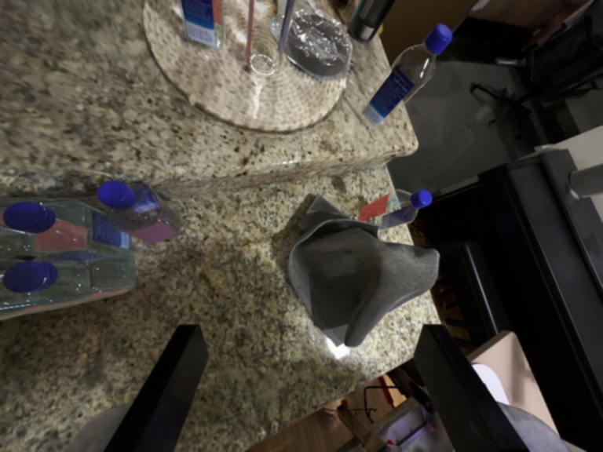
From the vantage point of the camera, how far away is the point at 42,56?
1.023 ft

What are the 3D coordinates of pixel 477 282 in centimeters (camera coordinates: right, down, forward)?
(88.8, 28.3, 109.9)

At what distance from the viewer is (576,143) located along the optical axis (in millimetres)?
1034

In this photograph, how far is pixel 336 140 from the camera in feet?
1.425

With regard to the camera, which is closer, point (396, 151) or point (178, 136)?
point (178, 136)

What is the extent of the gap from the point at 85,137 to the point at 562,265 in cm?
154.3

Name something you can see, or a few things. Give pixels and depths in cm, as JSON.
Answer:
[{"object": "grey towel", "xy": [352, 301], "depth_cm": 46.7}, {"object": "bottle", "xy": [139, 220], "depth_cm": 28.6}]

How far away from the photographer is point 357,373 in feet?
1.526

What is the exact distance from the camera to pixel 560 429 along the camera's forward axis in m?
1.115

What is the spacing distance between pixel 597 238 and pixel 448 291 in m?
0.791

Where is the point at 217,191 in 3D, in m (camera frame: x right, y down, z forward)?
(-0.175, -0.073, 0.456)

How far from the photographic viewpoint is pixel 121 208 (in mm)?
258

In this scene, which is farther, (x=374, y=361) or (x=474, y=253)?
(x=474, y=253)

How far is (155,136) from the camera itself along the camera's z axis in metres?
0.334

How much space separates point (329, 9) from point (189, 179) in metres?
0.520

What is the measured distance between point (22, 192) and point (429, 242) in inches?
77.68

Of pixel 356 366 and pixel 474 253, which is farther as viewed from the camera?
pixel 474 253

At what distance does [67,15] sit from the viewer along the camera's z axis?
334 mm
